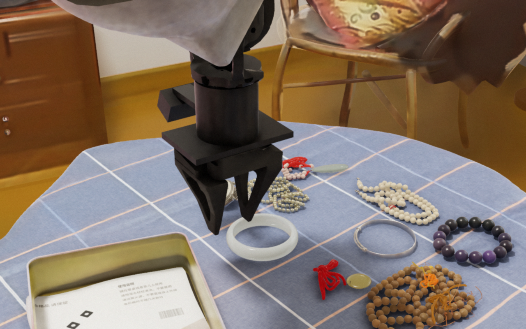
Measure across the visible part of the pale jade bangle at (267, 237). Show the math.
Physical size ~ 7.5 cm
Edges: (226, 237), (298, 237)
Size in the image = 298 - 226 = 72 px
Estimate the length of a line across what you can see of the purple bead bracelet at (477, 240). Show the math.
Physical size ~ 8.1 cm
Edges: (433, 240), (511, 240)
Size in the image = 511 - 433 = 78 px
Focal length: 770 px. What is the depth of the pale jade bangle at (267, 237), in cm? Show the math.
Depth = focal length * physical size / size in the image = 770 * 7.5 / 72 = 80.2 cm
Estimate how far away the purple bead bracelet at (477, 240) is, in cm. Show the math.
Depth = focal length * physical size / size in the image = 770 * 8.1 / 78 = 80.0 cm
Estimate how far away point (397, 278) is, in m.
0.754
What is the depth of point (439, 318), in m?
0.691
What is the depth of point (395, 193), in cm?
89.3
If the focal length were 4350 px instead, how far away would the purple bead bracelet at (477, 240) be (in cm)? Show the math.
Depth = focal length * physical size / size in the image = 4350 * 8.1 / 78 = 451.7 cm
